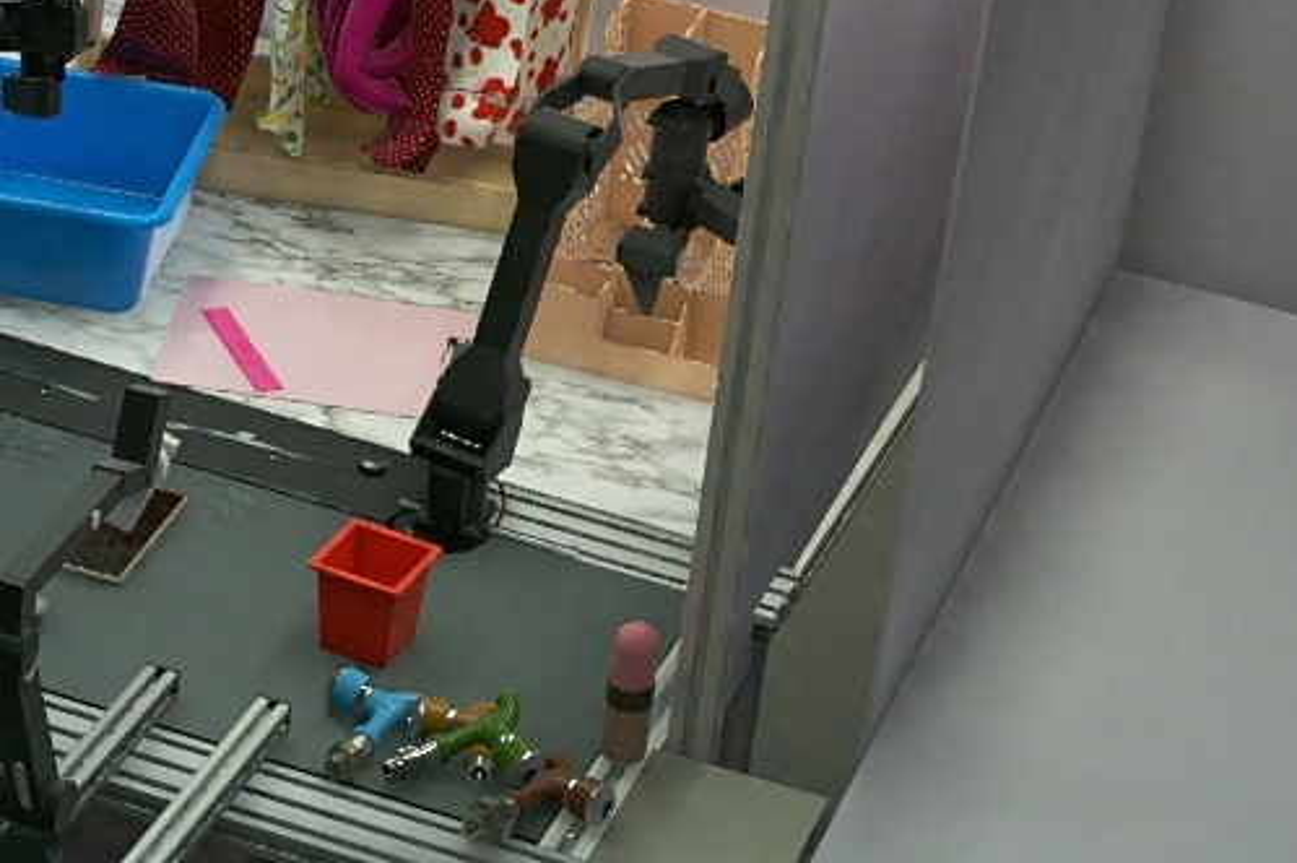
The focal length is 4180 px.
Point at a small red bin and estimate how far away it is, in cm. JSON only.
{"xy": [370, 560], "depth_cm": 377.5}
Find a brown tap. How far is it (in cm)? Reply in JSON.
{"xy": [549, 783], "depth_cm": 357.8}
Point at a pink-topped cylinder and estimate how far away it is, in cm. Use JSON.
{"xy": [627, 736], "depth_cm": 363.3}
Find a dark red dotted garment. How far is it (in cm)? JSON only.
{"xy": [170, 29], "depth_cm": 434.2}
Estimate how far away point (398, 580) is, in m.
3.77
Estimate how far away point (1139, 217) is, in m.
4.60
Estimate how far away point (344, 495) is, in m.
3.97
